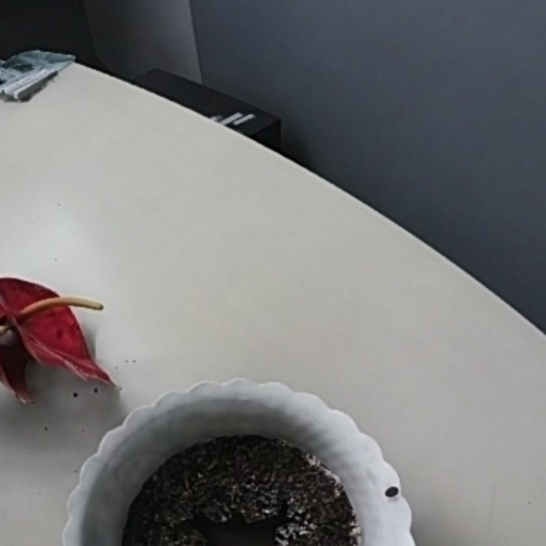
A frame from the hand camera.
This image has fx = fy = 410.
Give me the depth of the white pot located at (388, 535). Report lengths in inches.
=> 5
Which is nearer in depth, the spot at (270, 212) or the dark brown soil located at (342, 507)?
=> dark brown soil located at (342, 507)
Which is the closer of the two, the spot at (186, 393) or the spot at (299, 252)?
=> spot at (186, 393)
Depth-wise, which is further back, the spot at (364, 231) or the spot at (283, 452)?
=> spot at (364, 231)
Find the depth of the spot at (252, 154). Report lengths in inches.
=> 15
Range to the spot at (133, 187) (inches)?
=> 14
